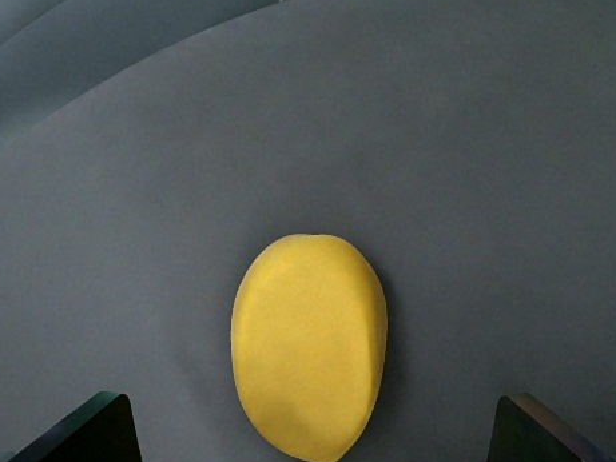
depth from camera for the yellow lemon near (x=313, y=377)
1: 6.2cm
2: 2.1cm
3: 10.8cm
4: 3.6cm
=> 3
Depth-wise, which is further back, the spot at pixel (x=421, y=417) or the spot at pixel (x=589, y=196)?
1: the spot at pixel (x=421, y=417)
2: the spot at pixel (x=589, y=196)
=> 2
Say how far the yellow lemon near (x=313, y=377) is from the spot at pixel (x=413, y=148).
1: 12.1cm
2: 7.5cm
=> 1
